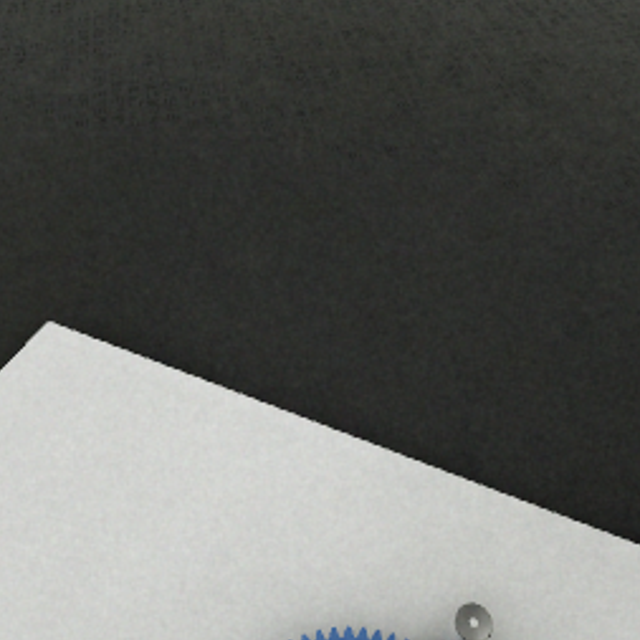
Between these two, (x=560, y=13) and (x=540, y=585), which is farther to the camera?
(x=560, y=13)

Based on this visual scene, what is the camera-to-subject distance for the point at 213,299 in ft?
0.630

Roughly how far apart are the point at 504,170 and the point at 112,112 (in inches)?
7.40

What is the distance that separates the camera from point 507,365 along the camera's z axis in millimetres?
163

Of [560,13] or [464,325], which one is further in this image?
[560,13]

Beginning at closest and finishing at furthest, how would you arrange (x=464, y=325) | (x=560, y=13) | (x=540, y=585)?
(x=540, y=585)
(x=464, y=325)
(x=560, y=13)

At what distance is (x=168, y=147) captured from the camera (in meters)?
0.257

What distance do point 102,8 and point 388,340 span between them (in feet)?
0.993

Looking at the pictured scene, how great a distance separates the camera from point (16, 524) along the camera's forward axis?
133mm

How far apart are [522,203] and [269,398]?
134 mm

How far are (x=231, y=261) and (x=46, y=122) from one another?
13.7 cm

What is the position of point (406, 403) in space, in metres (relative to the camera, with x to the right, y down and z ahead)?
(0.028, 0.028, 0.157)

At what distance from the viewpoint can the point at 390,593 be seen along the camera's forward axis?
0.372 ft

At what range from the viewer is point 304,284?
0.636 ft

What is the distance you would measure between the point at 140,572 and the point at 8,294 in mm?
124

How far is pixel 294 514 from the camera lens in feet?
0.422

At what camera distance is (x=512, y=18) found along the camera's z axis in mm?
327

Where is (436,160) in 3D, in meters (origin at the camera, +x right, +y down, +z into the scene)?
(0.053, -0.066, 0.239)

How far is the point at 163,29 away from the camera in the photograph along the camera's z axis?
1.106 ft

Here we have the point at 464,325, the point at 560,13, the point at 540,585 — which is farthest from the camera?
the point at 560,13

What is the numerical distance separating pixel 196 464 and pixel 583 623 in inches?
4.17

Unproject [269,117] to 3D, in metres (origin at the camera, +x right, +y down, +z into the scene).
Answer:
(-0.021, -0.091, 0.270)
